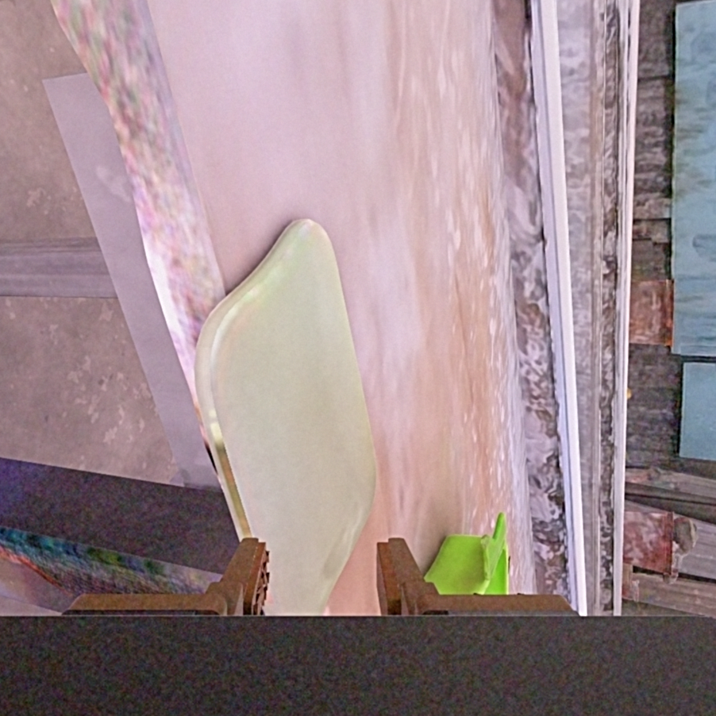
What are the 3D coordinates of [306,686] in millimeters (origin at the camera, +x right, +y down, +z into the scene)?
(-7, 42, 95)

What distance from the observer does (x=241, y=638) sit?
4.19 inches

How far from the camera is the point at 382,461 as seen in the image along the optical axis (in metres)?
0.433

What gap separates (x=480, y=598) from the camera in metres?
0.129

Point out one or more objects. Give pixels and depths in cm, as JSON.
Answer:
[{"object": "frosted box lid", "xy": [313, 518], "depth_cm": 32.3}, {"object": "long white board", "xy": [549, 67], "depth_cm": 66.1}]

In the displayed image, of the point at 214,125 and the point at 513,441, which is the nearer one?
the point at 214,125

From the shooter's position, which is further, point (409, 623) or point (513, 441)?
point (513, 441)

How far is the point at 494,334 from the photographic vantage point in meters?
0.686

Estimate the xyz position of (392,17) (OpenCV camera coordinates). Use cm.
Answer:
(2.1, -20.3, 41.3)

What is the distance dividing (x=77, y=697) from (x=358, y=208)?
0.318 metres

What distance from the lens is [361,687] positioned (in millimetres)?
95

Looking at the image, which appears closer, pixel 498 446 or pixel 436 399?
pixel 436 399

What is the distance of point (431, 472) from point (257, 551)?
0.352 metres

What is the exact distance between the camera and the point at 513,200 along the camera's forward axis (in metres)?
0.708

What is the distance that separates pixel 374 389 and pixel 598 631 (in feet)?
1.005

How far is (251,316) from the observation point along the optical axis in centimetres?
26.8

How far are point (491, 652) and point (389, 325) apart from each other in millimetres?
334

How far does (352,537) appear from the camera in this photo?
367 mm
